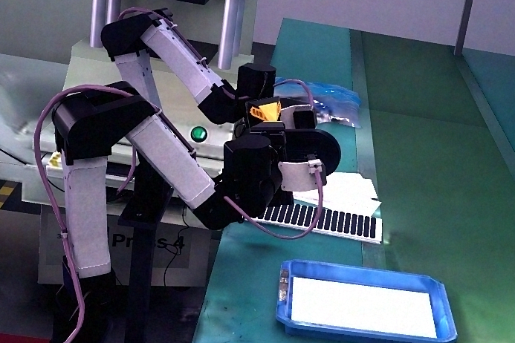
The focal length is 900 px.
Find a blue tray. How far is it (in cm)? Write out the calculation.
Location: (366, 276)
Edges: (277, 294), (452, 316)
Size in the image = √((452 - 277)² + (316 - 294)²) = 176 px
Real size ≈ 32.5 cm
Depth = focal length × real size / size in the image = 900 × 32.5 / 176 = 166.2 cm
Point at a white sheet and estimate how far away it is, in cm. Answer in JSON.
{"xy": [350, 189], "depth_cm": 224.1}
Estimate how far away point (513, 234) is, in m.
2.178
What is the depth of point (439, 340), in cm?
158.6
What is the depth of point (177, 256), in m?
2.796
